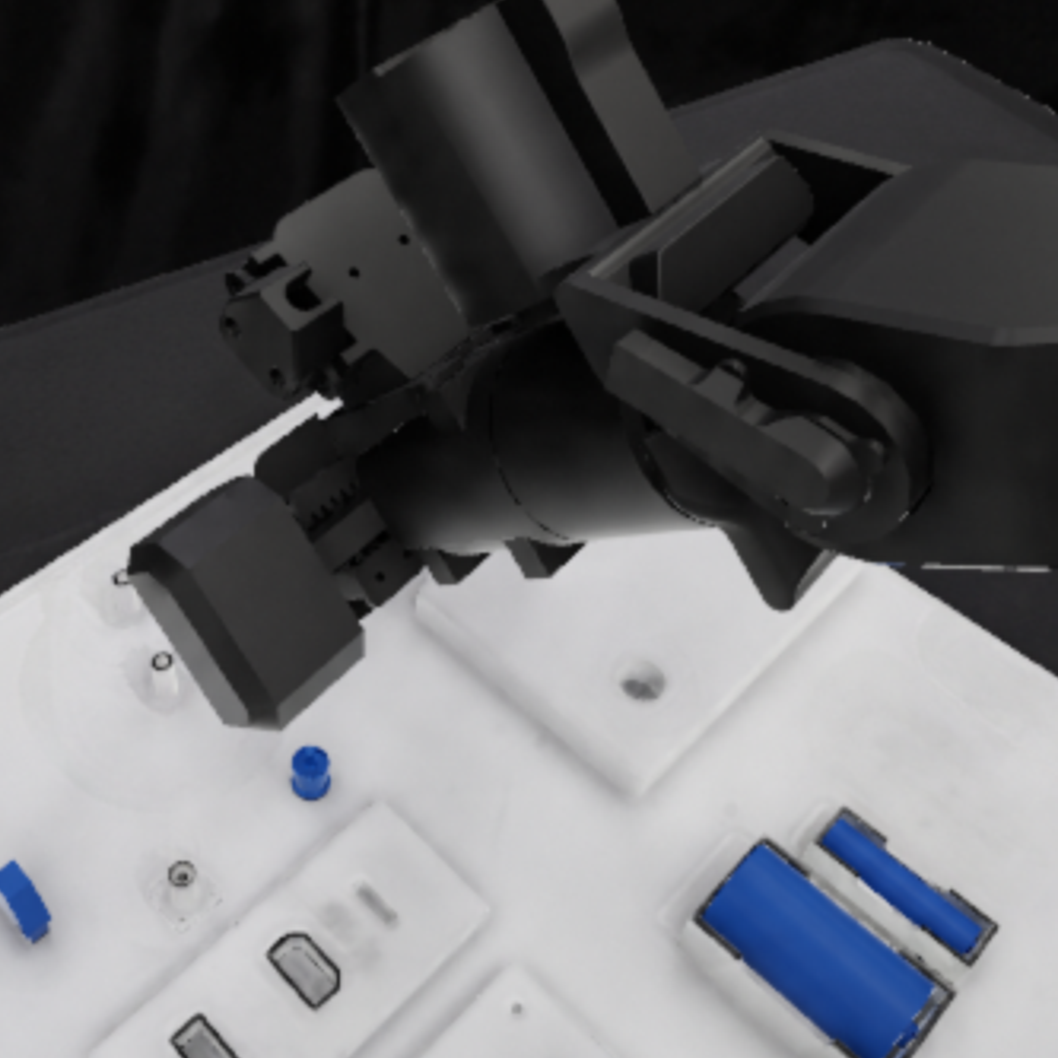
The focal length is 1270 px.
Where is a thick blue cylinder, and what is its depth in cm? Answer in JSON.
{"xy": [868, 1002], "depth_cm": 35.4}
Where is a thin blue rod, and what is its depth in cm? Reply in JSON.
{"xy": [919, 907], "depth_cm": 39.1}
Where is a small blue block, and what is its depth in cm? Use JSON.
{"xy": [30, 916], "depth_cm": 38.1}
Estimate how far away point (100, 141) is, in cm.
147.9
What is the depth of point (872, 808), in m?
0.43
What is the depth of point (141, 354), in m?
0.59
